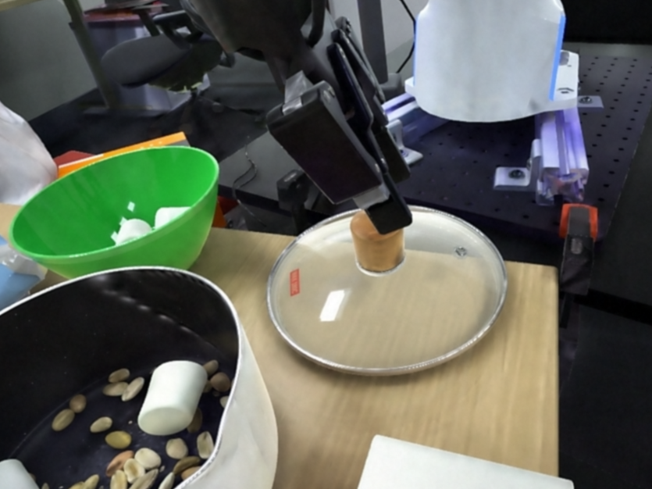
In this photo, of the spot at x=461, y=106 and the spot at x=10, y=420, the one closer to the camera is the spot at x=10, y=420.
Of the spot at x=381, y=51 and the spot at x=130, y=246, the one nearer the lens is the spot at x=130, y=246.
Of the spot at x=238, y=23 and the spot at x=147, y=287, the camera is closer to the spot at x=238, y=23.
The distance between the lens and the spot at x=545, y=17 is 39.6 cm.
The actual distance between the spot at x=147, y=287 and the glass pot lid seen at x=400, y=316 is close to 15.1 cm.
The estimated distance from the spot at x=545, y=17 to the spot at x=381, y=51 is 28.9 cm.
